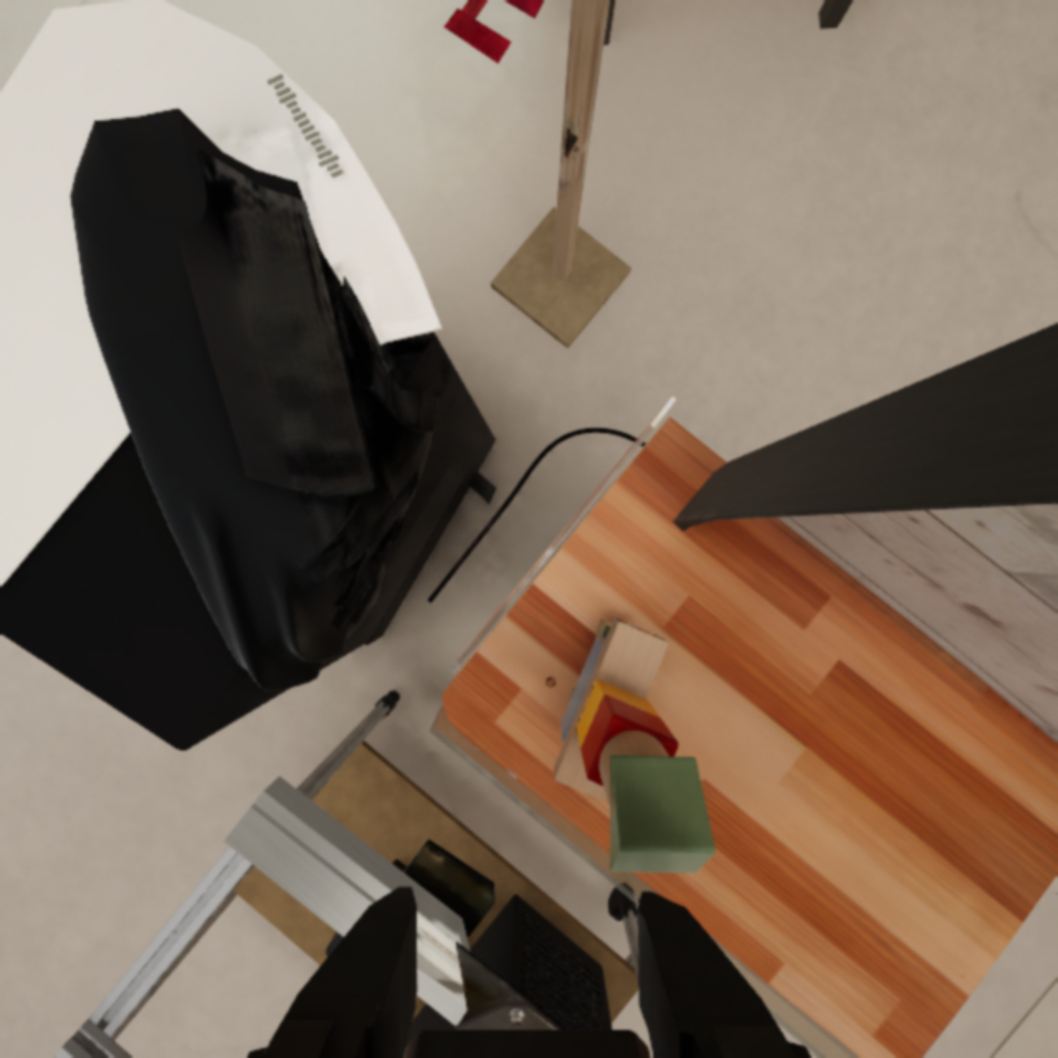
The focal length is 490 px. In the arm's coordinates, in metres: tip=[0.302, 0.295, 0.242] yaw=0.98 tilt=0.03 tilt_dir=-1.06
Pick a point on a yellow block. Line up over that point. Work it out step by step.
Yellow block: pixel (599, 688)
Spot straight below the gripper: (532, 683)
Gap right in the image ≈ 0.034 m
Gap up in the image ≈ 0.023 m
Image right, in the arm's axes = (cos(yaw), sin(yaw)) = (cos(0.98), sin(0.98)) = (0.557, 0.830)
Image up, in the arm's axes = (-sin(yaw), cos(yaw)) = (-0.830, 0.557)
Move = gap right × image right + gap up × image up = 0.034 × (0.557, 0.830) + 0.023 × (-0.830, 0.557) = (0.000, 0.041) m
Target = tip + move = (0.302, 0.295) + (0.000, 0.041) = (0.302, 0.336) m
Length of the move = √(0.000² + 0.041²) = 0.041 m
Lined up before moving (within 0.02 m)? 0.041 ≥ 0.02, so no
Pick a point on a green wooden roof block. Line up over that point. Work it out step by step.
Green wooden roof block: pixel (665, 832)
Spot straight below the gripper: (532, 683)
Gap right in the image ≈ 0.042 m
Gap up in the image ≈ 0.006 m (measured in the arm's xy plane; from this camera angle, the point appears below the landing spot)
Image right, in the arm's axes = (cos(yaw), sin(yaw)) = (cos(0.98), sin(0.98)) = (0.557, 0.830)
Image up, in the arm's axes = (-sin(yaw), cos(yaw)) = (-0.830, 0.557)
Move = gap right × image right + gap up × image up = 0.042 × (0.557, 0.830) + 0.006 × (-0.830, 0.557) = (0.018, 0.038) m
Target = tip + move = (0.302, 0.295) + (0.018, 0.038) = (0.320, 0.333) m
Length of the move = √(0.018² + 0.038²) = 0.042 m
Lined up before moving (within 0.02 m)? 0.042 ≥ 0.02, so no
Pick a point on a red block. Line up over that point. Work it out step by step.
Red block: pixel (619, 719)
Spot straight below the gripper: (532, 683)
Gap right in the image ≈ 0.036 m
Gap up in the image ≈ 0.023 m (measured in the arm's xy plane; from this camera angle, the point appears below the landing spot)
Image right, in the arm's axes = (cos(yaw), sin(yaw)) = (cos(0.98), sin(0.98)) = (0.557, 0.830)
Image up, in the arm's axes = (-sin(yaw), cos(yaw)) = (-0.830, 0.557)
Move = gap right × image right + gap up × image up = 0.036 × (0.557, 0.830) + 0.023 × (-0.830, 0.557) = (0.001, 0.043) m
Target = tip + move = (0.302, 0.295) + (0.001, 0.043) = (0.303, 0.338) m
Length of the move = √(0.001² + 0.043²) = 0.043 m
Lined up before moving (within 0.02 m)? 0.043 ≥ 0.02, so no
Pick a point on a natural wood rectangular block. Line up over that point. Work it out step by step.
Natural wood rectangular block: pixel (625, 655)
Spot straight below the gripper: (532, 683)
Gap right in the image ≈ 0.050 m
Gap up in the image ≈ 0.036 m
Image right, in the arm's axes = (cos(yaw), sin(yaw)) = (cos(0.98), sin(0.98)) = (0.557, 0.830)
Image up, in the arm's axes = (-sin(yaw), cos(yaw)) = (-0.830, 0.557)
Move = gap right × image right + gap up × image up = 0.050 × (0.557, 0.830) + 0.036 × (-0.830, 0.557) = (-0.002, 0.062) m
Target = tip + move = (0.302, 0.295) + (-0.002, 0.062) = (0.300, 0.357) m
Length of the move = √((-0.002)² + 0.062²) = 0.062 m
Lined up before moving (within 0.02 m)? 0.062 ≥ 0.02, so no
